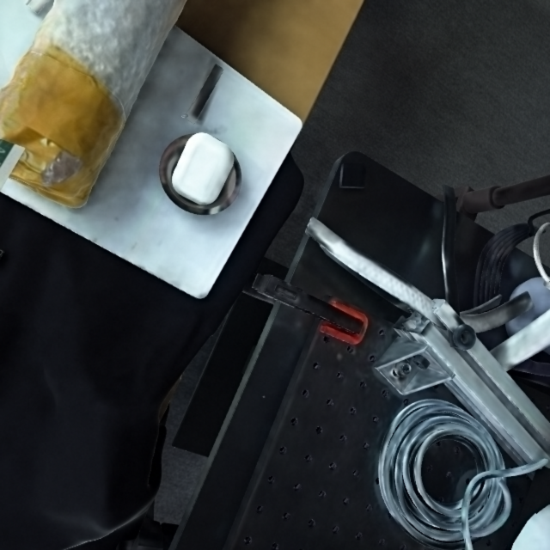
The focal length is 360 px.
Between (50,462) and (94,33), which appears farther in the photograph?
(50,462)

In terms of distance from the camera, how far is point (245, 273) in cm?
33.6

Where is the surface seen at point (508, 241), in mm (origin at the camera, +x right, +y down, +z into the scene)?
(252, -37, 387)

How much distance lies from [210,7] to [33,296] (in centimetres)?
31.1

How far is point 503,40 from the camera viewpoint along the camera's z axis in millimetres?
1368

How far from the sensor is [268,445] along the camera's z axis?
307 mm

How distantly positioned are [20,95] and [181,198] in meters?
0.12

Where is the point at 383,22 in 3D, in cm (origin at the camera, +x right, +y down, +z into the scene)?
(36.7, -85.2, 121.1)

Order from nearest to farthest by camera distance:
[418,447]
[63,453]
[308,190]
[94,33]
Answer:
[94,33] < [63,453] < [418,447] < [308,190]

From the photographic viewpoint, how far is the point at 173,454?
3.290 feet

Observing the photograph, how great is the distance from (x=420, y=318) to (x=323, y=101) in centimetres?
101.9

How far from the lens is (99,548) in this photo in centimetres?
30.3

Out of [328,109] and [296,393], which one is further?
[328,109]

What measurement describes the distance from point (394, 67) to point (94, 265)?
128.5 centimetres

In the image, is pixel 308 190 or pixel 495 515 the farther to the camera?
pixel 308 190

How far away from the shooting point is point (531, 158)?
1.41 metres

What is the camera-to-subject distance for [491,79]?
135.1 centimetres

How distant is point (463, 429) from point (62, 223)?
399 mm

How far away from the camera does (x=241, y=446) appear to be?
1.012 feet

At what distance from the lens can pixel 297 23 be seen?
372 mm

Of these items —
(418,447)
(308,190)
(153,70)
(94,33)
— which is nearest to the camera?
(94,33)

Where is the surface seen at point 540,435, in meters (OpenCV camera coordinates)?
(0.252, 0.152, 0.341)

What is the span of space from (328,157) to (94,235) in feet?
3.21
